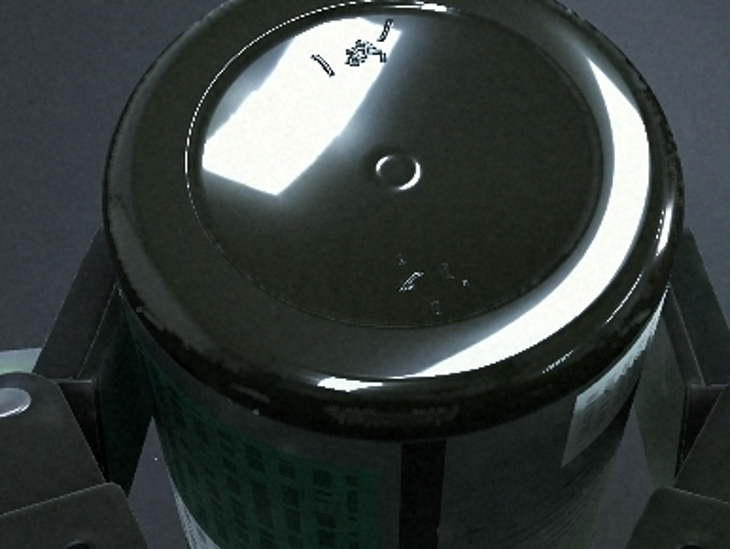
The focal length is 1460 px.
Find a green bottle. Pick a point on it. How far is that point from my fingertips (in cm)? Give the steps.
Where the fingertips would meet: at (393, 272), depth ≈ 19.1 cm
Green bottle: at (303, 220), depth ≈ 15.5 cm
Forward = object depth - fingertip depth = 15.5 - 19.1 = -3.6 cm
Right of the fingertips ≈ -0.9 cm
Down from the fingertips ≈ -0.7 cm
Distance = √(forward² + right² + down²) = √((-3.6)² + (-0.9)² + (-0.7)²) = 3.8 cm
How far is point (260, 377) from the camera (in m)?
0.142
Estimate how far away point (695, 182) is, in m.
0.316
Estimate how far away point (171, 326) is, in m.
0.146
